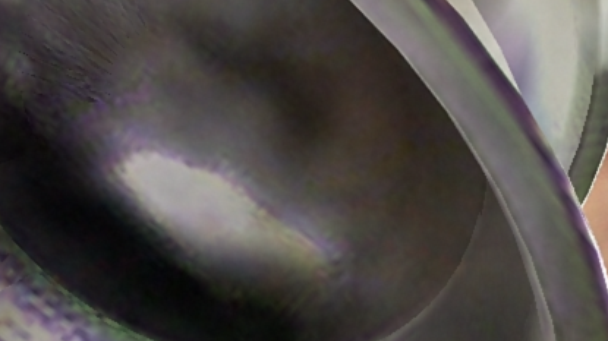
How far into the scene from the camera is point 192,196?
209 mm

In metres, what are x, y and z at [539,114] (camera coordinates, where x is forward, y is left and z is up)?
(0.303, -0.071, 0.017)

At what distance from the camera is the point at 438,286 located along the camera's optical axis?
19.1 cm

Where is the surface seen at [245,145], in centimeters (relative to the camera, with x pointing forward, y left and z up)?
(19.8, 1.1, 0.5)

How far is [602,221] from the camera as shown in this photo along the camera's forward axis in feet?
1.399

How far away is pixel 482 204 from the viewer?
17.7cm

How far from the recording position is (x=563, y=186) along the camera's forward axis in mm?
97

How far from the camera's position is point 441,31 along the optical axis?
94 millimetres

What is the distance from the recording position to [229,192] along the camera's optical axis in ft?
0.672

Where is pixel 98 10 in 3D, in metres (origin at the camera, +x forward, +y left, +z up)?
(0.193, 0.036, 0.029)

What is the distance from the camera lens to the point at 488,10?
1.114 feet

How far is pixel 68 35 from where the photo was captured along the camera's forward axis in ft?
0.652
